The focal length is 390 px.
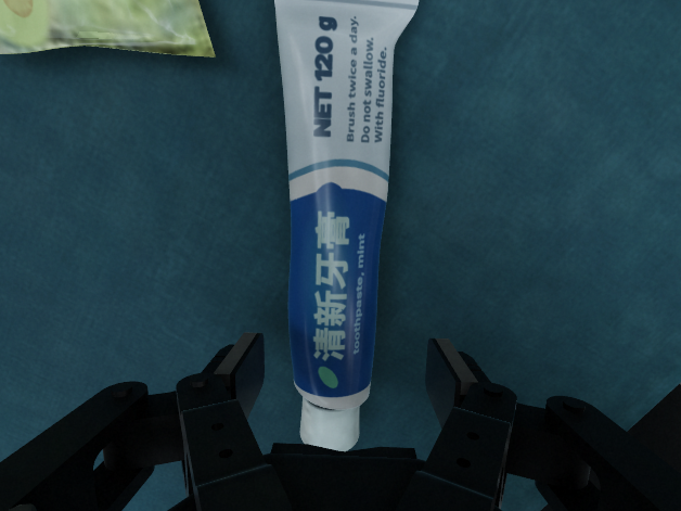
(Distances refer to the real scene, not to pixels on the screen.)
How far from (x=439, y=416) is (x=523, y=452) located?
0.109ft

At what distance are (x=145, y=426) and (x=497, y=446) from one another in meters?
0.08

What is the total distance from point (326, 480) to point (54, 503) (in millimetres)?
52

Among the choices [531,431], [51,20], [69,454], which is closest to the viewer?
[69,454]

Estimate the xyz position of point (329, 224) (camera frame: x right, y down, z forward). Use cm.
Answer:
(-0.4, -1.2, 15.0)

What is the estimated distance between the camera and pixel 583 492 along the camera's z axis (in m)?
0.09

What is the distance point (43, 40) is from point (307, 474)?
168 mm

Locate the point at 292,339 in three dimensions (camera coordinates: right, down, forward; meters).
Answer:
(-0.021, 0.037, 0.167)

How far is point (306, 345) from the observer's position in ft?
0.53

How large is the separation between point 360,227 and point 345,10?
79 millimetres

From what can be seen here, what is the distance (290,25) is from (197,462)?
13.9 centimetres

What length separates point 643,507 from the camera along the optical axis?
68 millimetres

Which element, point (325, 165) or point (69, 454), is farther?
point (325, 165)

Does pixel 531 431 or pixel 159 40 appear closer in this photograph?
pixel 531 431

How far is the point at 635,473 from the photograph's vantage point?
0.242 feet

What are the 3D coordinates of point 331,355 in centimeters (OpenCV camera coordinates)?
(-0.4, 4.2, 16.0)

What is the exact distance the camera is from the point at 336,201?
149 mm

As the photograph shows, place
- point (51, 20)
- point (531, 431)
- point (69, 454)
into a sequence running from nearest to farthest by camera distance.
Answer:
point (69, 454) < point (531, 431) < point (51, 20)

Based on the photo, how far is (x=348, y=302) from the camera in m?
0.16

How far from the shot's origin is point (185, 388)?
0.332ft

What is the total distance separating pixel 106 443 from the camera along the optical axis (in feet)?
0.28

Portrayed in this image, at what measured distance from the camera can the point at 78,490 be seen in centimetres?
7.7
